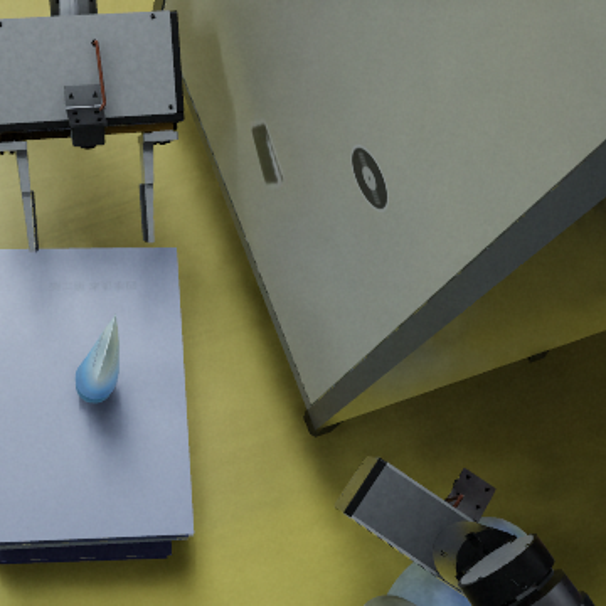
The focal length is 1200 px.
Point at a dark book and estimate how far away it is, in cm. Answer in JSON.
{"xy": [142, 547], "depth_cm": 103.4}
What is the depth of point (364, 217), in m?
0.765
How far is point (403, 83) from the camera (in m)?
0.658
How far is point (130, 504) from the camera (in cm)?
97.7
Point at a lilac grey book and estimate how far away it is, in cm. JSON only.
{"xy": [63, 477], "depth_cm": 97.6}
